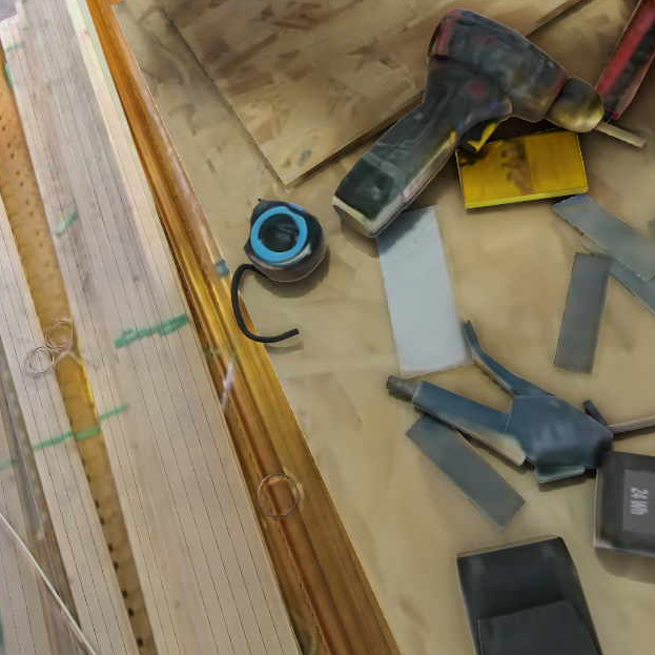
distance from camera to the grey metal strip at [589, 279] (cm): 48.3
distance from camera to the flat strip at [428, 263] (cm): 50.9
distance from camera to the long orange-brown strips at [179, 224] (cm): 143.5
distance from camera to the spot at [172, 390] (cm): 125.4
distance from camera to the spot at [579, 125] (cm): 49.9
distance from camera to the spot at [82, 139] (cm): 145.1
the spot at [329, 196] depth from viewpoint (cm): 54.4
